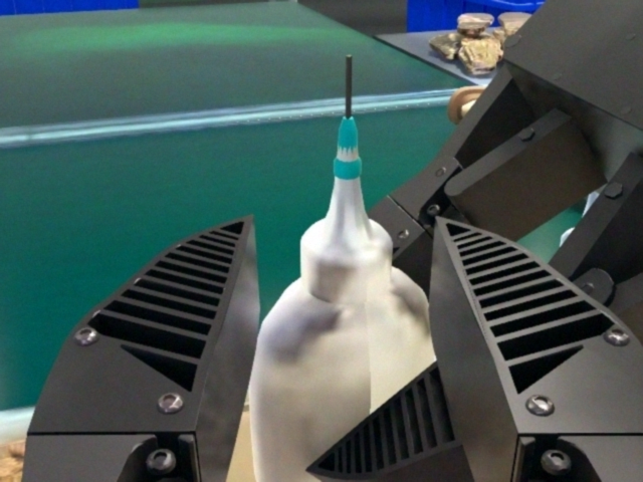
**What's the length of the vector from the spot at pixel (432,283) to the spot at pixel (553,388)?
A. 2.1 inches
B. 0.6 inches
C. 1.1 inches**
A

**Which lies at a shorter distance from the camera: the spot at pixel (553,388) or the spot at pixel (432,283)?
A. the spot at pixel (553,388)
B. the spot at pixel (432,283)**
A

**In this picture, how far from the camera is the spot at pixel (381,372)?
A. 7.1 inches
B. 3.7 inches**
A

**Report the point-to-point distance between the spot at pixel (127,233) and the spot at pixel (565,64).
A. 14.2 inches
B. 8.2 inches**
A

**For this image, determine the depth of the spot at pixel (127,233).
A. 31.3 inches
B. 19.6 inches**
B

